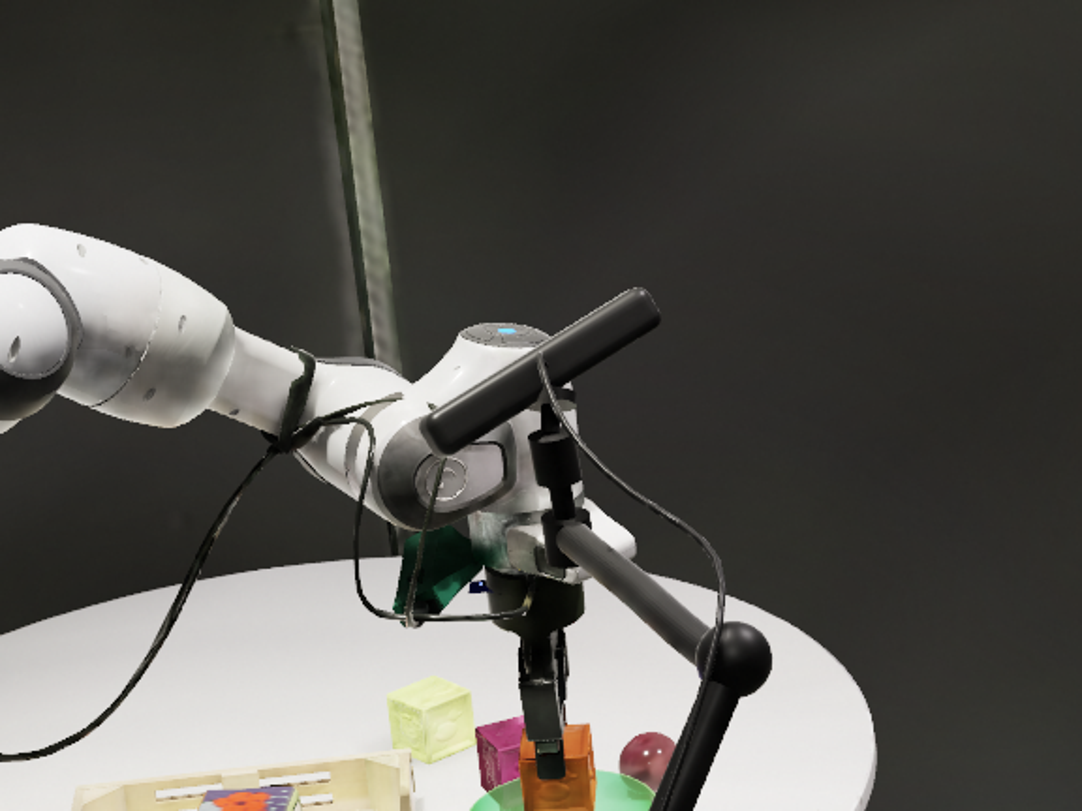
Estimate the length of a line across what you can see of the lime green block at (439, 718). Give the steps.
Physical size ≈ 7.4 cm
Endpoints: (390, 725), (473, 714)
Size in the image = sqrt((473 - 390)^2 + (725 - 714)^2) = 84 px
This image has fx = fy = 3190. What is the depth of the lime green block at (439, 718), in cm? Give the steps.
Distance = focal length * physical size / size in the image = 3190 * 7.4 / 84 = 281.0 cm
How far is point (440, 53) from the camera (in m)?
3.29
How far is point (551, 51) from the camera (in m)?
3.31
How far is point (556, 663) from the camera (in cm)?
243.4
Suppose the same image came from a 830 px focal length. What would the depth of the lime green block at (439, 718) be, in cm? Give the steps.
Distance = focal length * physical size / size in the image = 830 * 7.4 / 84 = 73.1 cm
